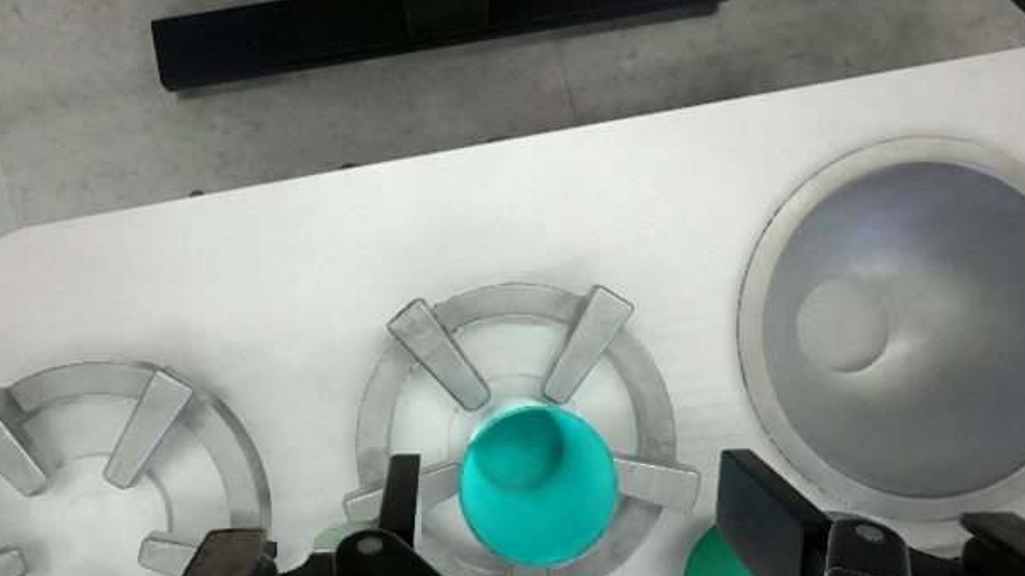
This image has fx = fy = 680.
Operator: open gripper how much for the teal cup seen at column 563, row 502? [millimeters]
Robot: Close to 49 millimeters.
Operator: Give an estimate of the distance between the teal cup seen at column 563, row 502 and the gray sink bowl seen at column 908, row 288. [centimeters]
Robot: Roughly 23.2 centimeters.
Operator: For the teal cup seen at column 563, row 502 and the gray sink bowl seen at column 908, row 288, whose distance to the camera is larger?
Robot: The farther one is the gray sink bowl.
